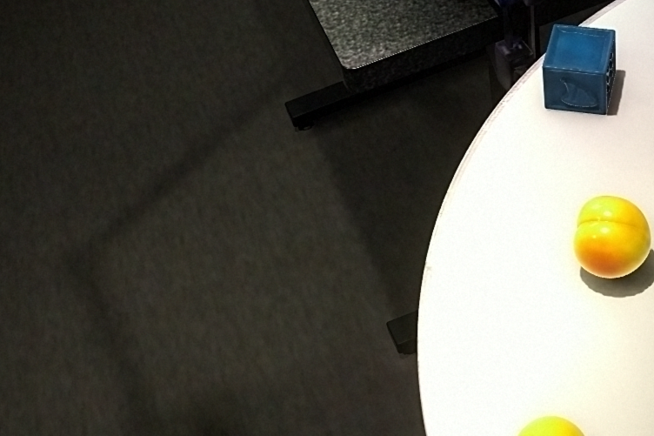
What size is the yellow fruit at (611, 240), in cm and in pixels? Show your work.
Physical size: about 6.2 cm
Endpoints: (605, 277), (620, 197)
Size in pixels = sqrt((620 - 605)^2 + (277 - 197)^2) = 81 px
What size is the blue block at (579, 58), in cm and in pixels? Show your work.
Physical size: about 7.5 cm
Endpoints: (574, 111), (583, 26)
Size in pixels = sqrt((583 - 574)^2 + (111 - 26)^2) = 85 px
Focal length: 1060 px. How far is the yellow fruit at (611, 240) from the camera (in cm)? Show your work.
Distance from the camera = focal length * physical size / size in pixels = 1060 * 6.2 / 81 = 81.1 cm
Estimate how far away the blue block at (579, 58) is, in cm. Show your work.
Distance from the camera = focal length * physical size / size in pixels = 1060 * 7.5 / 85 = 93.5 cm
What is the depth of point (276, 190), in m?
2.396
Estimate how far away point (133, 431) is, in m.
2.069
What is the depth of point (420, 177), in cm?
233.6
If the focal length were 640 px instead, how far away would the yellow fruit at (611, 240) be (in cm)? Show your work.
Distance from the camera = focal length * physical size / size in pixels = 640 * 6.2 / 81 = 49.0 cm
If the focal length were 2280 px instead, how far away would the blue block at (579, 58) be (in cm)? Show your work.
Distance from the camera = focal length * physical size / size in pixels = 2280 * 7.5 / 85 = 201.2 cm
